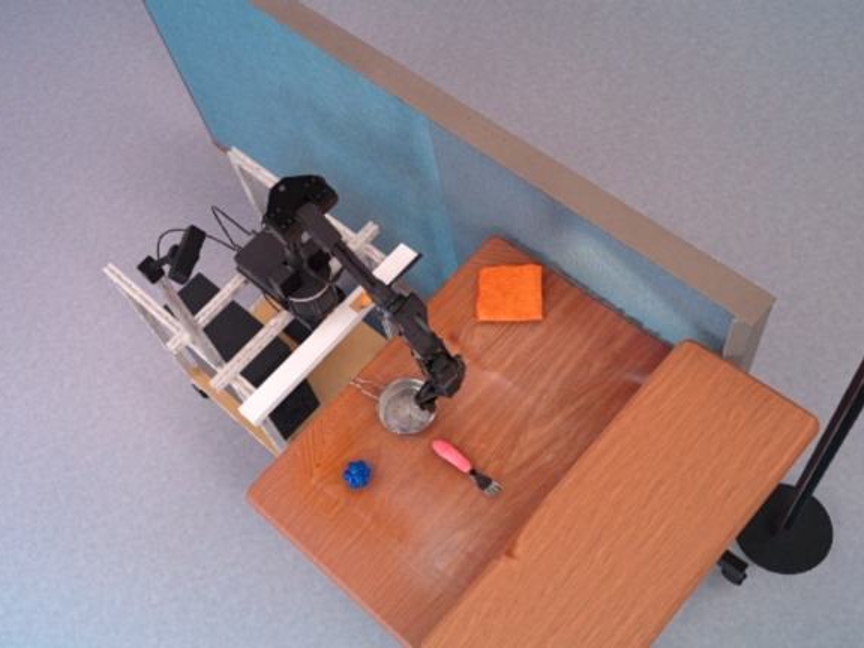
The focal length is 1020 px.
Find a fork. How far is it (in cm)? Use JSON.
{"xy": [450, 456], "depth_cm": 162.8}
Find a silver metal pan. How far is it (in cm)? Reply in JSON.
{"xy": [410, 422], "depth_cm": 168.8}
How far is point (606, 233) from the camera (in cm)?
152.9
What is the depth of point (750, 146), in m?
2.528
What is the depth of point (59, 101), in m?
3.112
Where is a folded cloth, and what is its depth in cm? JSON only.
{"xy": [518, 291], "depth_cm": 175.2}
